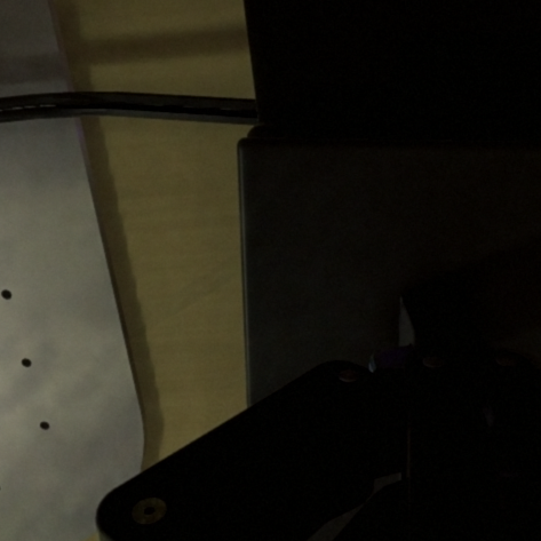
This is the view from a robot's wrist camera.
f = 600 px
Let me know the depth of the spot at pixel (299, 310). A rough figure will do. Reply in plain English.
17 cm or so.

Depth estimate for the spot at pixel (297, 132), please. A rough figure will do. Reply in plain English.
Its depth is about 17 cm.

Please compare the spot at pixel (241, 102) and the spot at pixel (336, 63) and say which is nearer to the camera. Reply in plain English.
The spot at pixel (336, 63), it seems.

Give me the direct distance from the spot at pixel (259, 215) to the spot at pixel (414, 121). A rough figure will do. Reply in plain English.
Straight line: 6 cm.

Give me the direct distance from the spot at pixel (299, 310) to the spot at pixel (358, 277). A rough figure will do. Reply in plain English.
2 cm or so.

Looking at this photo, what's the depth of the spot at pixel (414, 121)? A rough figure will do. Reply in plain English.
I'd estimate 18 cm.

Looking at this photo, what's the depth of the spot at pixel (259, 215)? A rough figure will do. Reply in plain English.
Roughly 16 cm from the viewpoint.

